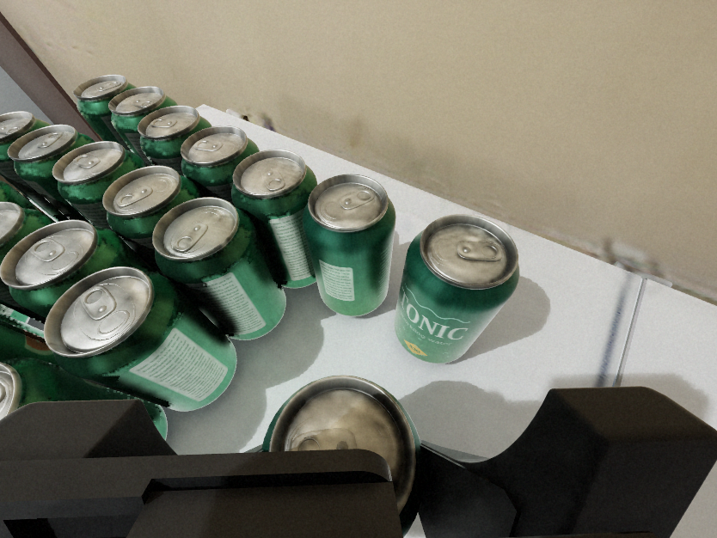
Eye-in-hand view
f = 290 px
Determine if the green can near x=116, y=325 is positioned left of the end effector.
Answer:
yes
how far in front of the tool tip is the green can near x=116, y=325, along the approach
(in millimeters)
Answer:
32
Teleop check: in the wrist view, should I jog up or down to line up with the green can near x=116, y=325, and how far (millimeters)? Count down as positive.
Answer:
-52
